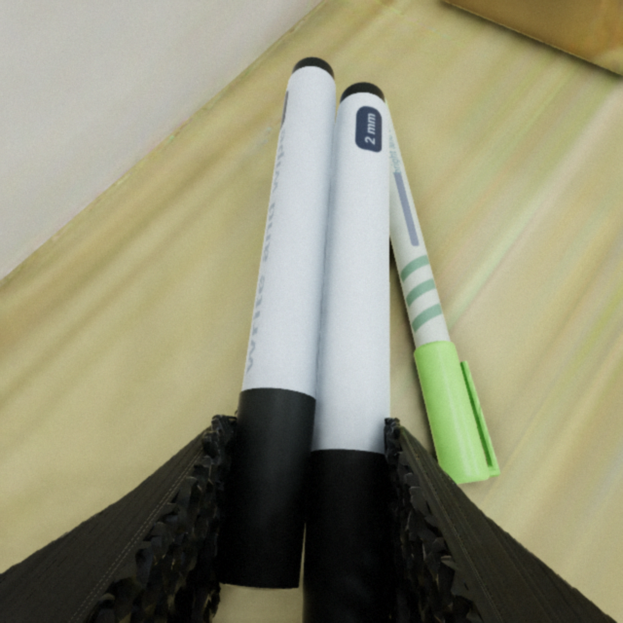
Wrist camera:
the black white marker at (312, 128) range from camera - 13 centimetres
depth reading for the spot at (503, 384) - 14 centimetres
camera depth of the spot at (21, 296) - 16 centimetres
the spot at (112, 243) depth from viewpoint - 16 centimetres
nearer the camera, the spot at (405, 229) or the spot at (279, 598) - The spot at (279, 598)
distance between the black white marker at (312, 128) and the spot at (461, 378) - 8 centimetres
d(the spot at (112, 243), the spot at (279, 598)) - 13 centimetres
Euclidean distance the spot at (100, 363) to the spot at (21, 296) - 4 centimetres
